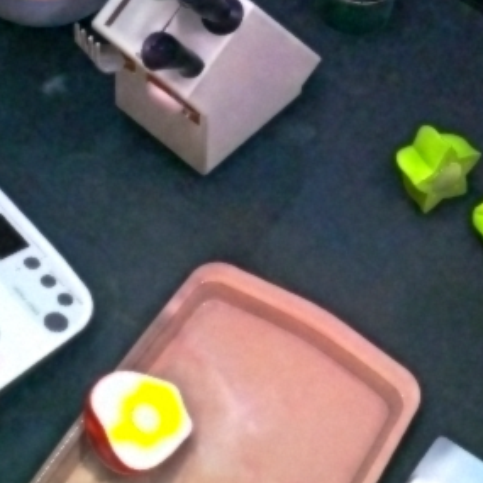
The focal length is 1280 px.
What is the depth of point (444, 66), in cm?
85.2
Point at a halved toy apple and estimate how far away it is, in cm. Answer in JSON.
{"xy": [155, 417], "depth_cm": 66.6}
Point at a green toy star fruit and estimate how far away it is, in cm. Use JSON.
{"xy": [444, 161], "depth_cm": 76.1}
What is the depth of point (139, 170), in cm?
77.7
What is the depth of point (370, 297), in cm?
75.0
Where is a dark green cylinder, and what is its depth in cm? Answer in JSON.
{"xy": [338, 14], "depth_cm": 84.3}
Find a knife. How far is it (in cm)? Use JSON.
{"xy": [158, 51], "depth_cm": 63.0}
